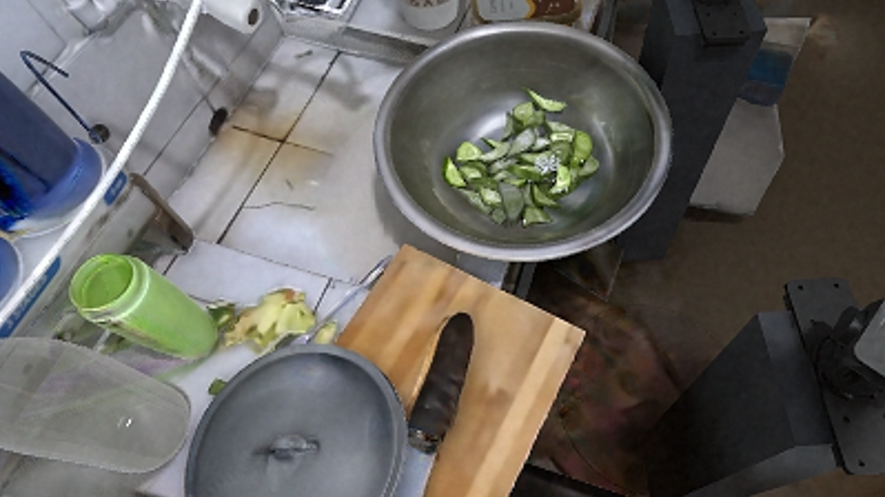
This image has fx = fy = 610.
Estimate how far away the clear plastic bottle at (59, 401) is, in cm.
47.0
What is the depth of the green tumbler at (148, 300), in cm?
55.9
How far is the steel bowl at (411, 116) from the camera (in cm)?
70.0
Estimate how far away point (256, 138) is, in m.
0.92
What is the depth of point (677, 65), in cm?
98.1
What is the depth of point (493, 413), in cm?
61.9
